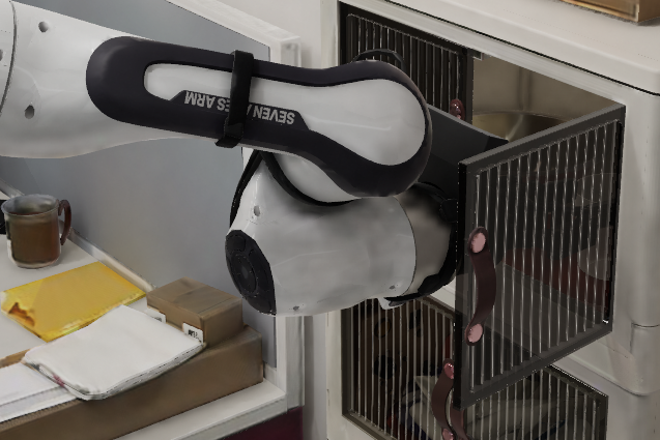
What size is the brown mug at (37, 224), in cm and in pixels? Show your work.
Actual size ≈ 13.9 cm
Endpoints: (33, 193), (44, 266)
Size in pixels = √((44 − 33)² + (266 − 193)²) = 74 px
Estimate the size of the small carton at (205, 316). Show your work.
Actual size ≈ 15.7 cm
Endpoints: (146, 293), (242, 331)
Size in pixels = √((242 − 146)² + (331 − 293)²) = 103 px
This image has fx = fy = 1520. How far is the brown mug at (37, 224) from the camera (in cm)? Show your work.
Distance = focal length × actual size ÷ size in pixels = 1520 × 13.9 ÷ 74 = 285.5 cm
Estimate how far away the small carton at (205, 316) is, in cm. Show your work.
Distance = focal length × actual size ÷ size in pixels = 1520 × 15.7 ÷ 103 = 231.7 cm
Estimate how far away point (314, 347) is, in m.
2.333
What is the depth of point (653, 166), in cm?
120.1
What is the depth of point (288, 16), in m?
2.183
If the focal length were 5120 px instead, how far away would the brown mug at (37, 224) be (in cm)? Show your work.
Distance = focal length × actual size ÷ size in pixels = 5120 × 13.9 ÷ 74 = 961.7 cm
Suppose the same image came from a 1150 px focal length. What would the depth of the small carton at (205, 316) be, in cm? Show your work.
Distance = focal length × actual size ÷ size in pixels = 1150 × 15.7 ÷ 103 = 175.3 cm
